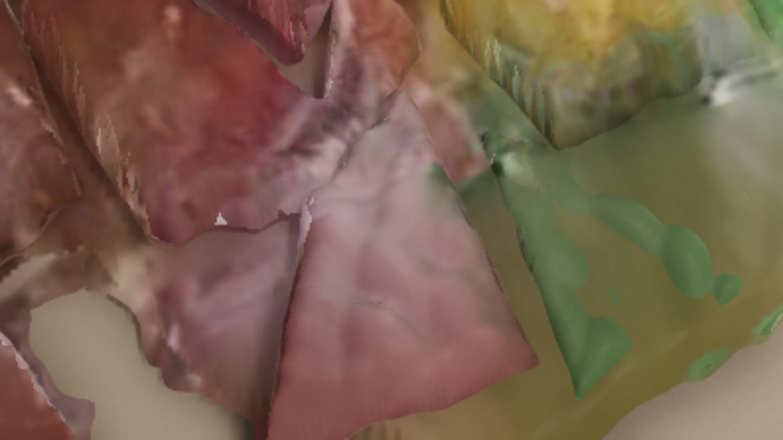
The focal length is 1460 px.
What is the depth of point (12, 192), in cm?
13.9
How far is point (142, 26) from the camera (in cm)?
14.6
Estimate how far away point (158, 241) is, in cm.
14.2
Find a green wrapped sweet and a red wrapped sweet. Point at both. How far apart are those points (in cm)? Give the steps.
Green wrapped sweet: at (638, 231), depth ≈ 15.2 cm
Red wrapped sweet: at (200, 125), depth ≈ 14.5 cm
Offset in the image plane ≈ 4.5 cm
Depth offset = 15.2 - 14.5 = 0.7 cm
Straight-line distance = √(offset in the image plane² + depth offset²) = √(4.5² + 0.7²) = 4.6 cm
